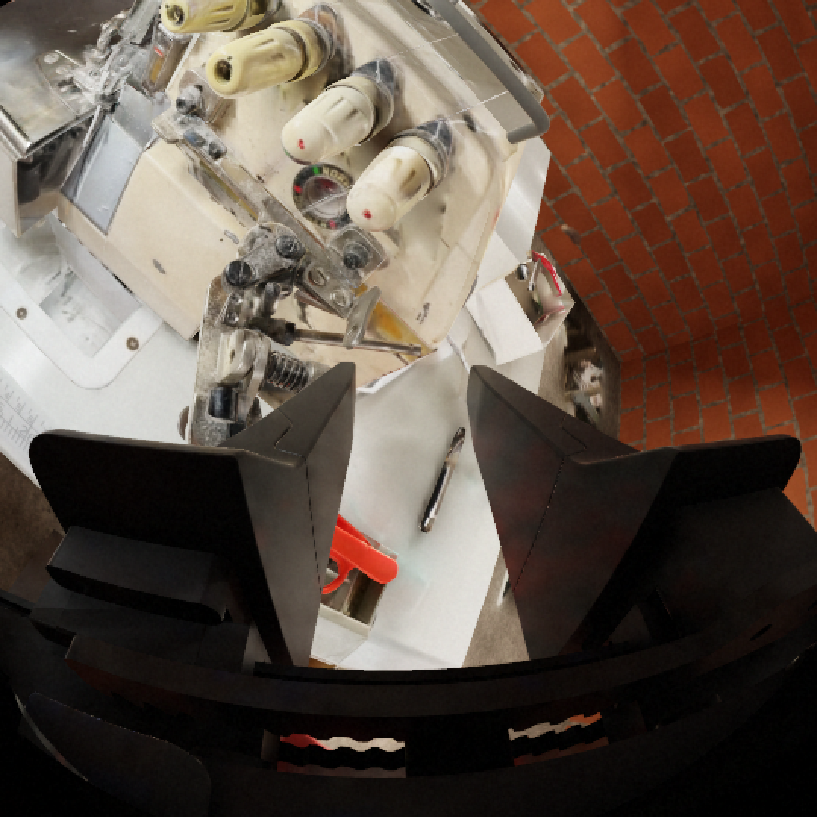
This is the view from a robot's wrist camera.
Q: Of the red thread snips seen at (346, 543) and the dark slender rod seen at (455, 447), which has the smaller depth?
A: The red thread snips
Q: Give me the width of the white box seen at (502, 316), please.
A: About 8.8 cm
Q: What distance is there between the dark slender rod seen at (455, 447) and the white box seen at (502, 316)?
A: About 14.5 cm
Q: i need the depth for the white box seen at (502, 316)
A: About 42.5 cm
